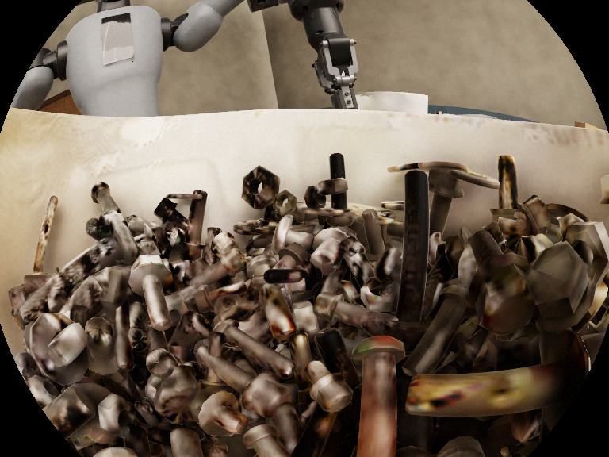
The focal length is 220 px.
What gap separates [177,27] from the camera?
0.33m

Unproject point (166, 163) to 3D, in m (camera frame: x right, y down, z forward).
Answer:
(-0.056, -0.027, 0.075)

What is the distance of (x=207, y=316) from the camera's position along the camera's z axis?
0.211ft

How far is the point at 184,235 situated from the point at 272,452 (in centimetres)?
7.0

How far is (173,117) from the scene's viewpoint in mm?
74

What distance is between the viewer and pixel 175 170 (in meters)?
0.08

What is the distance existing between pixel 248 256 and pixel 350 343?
0.04 m

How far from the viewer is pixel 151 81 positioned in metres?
0.32

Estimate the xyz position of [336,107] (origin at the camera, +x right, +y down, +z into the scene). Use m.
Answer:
(0.042, -0.157, 0.253)

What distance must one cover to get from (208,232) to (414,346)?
72 mm

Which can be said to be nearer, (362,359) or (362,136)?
(362,359)

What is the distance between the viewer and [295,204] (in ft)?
0.21

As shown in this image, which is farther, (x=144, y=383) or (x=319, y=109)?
(x=319, y=109)

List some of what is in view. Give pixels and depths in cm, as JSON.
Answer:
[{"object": "cap screw", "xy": [283, 228], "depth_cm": 6.1}, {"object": "bolt", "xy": [257, 348], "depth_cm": 4.1}]

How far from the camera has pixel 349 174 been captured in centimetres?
7.2

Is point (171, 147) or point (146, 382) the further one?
point (171, 147)

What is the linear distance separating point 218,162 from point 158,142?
29 millimetres

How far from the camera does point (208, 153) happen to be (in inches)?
3.12
